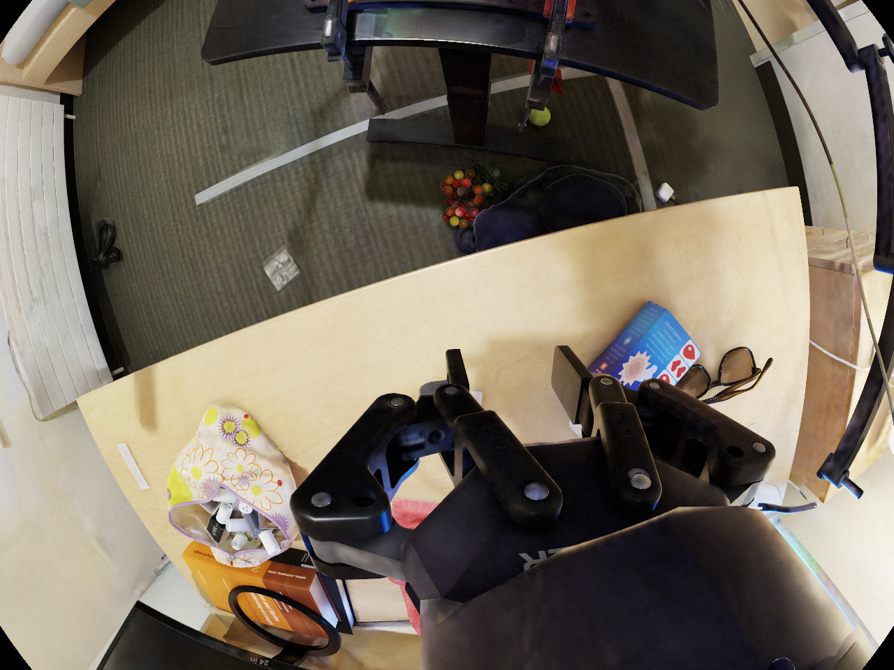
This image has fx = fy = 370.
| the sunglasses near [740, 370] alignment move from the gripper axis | Right: 0.337 m and down: 0.089 m |
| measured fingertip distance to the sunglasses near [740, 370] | 0.377 m |
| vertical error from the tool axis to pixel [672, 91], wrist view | Up: 0.215 m |
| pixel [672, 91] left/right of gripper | Right |
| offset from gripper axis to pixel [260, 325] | Left: 0.231 m and down: 0.047 m |
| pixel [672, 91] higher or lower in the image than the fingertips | Higher |
